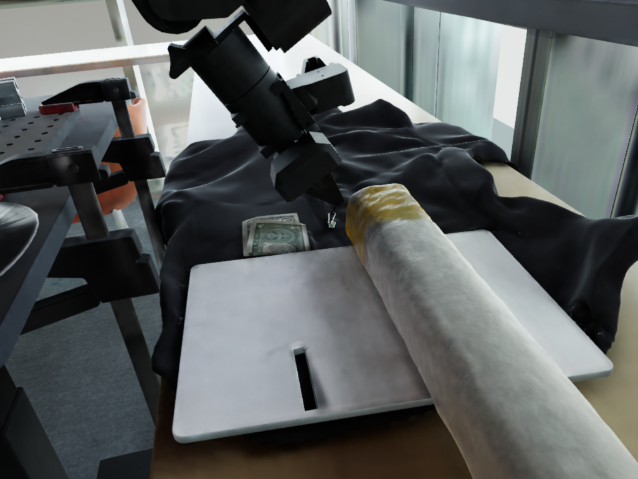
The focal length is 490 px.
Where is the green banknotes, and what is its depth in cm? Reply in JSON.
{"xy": [266, 229], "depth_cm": 51.8}
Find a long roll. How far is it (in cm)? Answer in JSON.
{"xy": [488, 353], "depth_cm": 27.3}
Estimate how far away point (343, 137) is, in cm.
75.1
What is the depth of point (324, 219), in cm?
55.9
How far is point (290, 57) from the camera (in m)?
1.605
